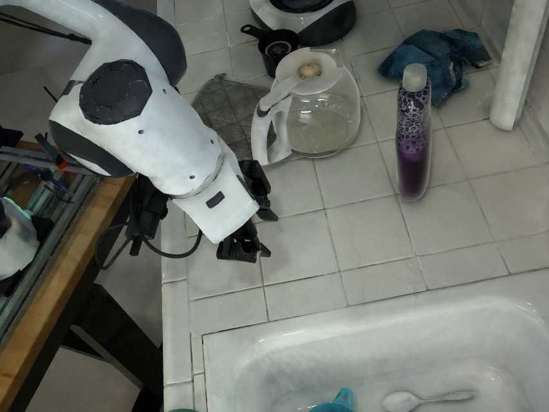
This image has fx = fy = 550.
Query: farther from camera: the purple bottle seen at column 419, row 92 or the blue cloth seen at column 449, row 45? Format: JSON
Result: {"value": "blue cloth"}
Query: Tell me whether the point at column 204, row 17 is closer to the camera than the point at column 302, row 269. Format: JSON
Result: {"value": false}
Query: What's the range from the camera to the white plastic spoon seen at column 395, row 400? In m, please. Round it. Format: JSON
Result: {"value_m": 0.87}
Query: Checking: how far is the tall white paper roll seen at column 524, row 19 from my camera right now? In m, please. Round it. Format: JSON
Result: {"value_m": 0.74}
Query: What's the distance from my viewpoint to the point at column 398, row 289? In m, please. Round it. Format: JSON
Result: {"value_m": 0.77}
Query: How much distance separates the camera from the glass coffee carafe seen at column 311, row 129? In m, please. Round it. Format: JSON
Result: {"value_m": 0.85}
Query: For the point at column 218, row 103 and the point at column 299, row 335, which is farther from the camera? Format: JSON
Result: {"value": "point at column 218, row 103"}
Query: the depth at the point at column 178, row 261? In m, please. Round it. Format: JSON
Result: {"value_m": 0.85}
